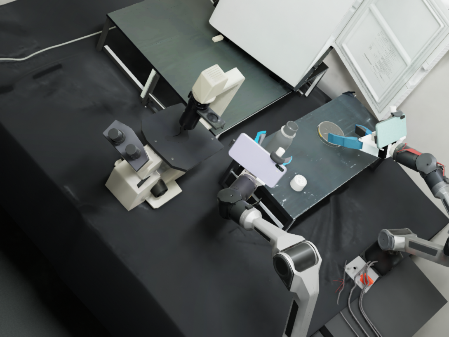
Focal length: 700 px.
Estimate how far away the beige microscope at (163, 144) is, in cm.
190.6
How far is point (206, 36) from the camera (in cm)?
223.1
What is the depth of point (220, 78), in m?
1.702
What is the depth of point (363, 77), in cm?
230.7
